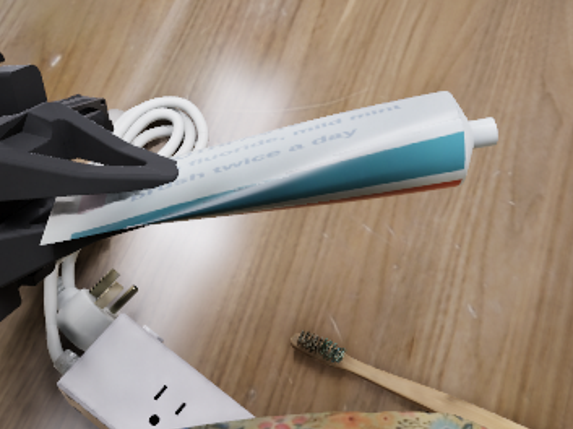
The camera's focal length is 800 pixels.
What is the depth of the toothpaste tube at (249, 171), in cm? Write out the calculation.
Physical size: about 17.2 cm
Endpoints: (53, 204), (496, 131)
Size in pixels = sqrt((496 - 53)^2 + (204 - 131)^2) = 449 px
Distance from the camera = focal length * physical size / size in pixels = 800 * 17.2 / 449 = 30.6 cm
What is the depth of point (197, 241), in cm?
48.2
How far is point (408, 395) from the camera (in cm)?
46.5
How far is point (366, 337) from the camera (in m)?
0.481
